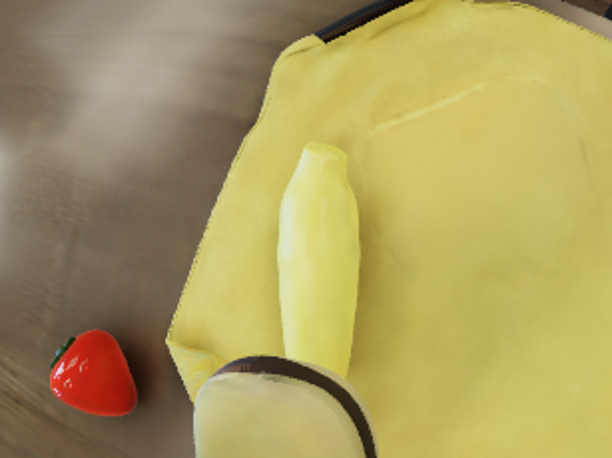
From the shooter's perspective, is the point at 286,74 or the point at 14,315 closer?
the point at 286,74

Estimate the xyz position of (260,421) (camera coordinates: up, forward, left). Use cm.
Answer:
(-4.6, 10.7, 1.1)

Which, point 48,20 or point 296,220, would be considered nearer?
point 296,220

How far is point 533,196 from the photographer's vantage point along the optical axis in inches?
7.34

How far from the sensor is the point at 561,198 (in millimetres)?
183

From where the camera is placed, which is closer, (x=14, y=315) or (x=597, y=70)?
(x=597, y=70)

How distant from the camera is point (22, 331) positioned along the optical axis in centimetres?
24.2

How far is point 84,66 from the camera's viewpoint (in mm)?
253

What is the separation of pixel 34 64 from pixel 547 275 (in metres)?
0.319

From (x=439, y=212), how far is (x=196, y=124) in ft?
0.406

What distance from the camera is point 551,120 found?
18.9 centimetres

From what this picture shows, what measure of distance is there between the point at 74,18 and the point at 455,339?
29.0 cm

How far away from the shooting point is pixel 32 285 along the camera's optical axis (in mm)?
243

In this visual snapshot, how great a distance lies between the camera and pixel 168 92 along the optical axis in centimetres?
23.5

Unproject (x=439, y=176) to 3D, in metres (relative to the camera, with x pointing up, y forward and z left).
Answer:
(0.024, 0.197, -0.057)

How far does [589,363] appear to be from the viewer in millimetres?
171

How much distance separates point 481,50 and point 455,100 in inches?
1.18
